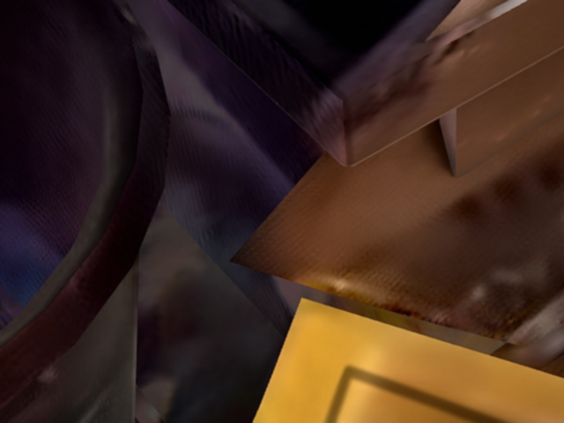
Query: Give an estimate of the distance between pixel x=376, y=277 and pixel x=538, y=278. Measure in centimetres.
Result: 4.8 centimeters.
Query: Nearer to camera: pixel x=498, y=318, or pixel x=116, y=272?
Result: Pixel x=116, y=272.
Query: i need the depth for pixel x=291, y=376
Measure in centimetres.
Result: 37.9 centimeters.
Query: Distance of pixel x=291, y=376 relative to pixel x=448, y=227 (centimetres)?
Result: 7.0 centimeters.
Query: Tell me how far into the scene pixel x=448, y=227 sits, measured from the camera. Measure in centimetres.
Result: 42.2 centimeters.
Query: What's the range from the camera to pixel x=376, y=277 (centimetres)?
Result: 41.1 centimeters.
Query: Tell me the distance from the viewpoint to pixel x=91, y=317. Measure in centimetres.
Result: 35.9 centimeters.
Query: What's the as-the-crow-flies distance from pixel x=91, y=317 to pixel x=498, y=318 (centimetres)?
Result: 12.0 centimeters.
